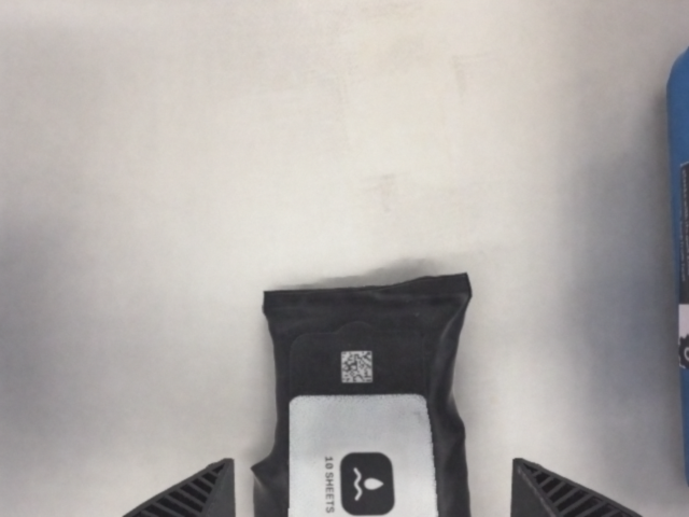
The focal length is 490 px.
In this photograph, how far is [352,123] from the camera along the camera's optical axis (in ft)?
0.715

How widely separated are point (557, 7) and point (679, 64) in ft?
0.191

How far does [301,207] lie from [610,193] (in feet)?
0.448

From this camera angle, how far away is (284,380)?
19.4cm

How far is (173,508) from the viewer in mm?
130

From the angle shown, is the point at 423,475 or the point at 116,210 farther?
the point at 116,210

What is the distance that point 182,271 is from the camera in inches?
8.32

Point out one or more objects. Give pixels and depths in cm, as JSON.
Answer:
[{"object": "black packet", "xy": [378, 442], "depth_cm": 18.3}]

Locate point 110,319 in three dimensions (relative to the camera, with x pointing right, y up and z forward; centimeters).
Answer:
(-10.1, -2.6, 20.9)

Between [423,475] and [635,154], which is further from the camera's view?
[635,154]

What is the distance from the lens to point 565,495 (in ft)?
0.435

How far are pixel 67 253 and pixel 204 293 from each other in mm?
62

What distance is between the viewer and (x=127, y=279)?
211 mm

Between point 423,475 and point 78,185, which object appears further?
point 78,185

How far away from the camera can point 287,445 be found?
7.40 inches

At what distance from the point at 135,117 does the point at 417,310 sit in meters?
0.150

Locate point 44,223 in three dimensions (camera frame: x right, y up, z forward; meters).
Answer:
(-0.131, 0.015, 0.213)

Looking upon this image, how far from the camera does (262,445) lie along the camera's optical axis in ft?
0.672
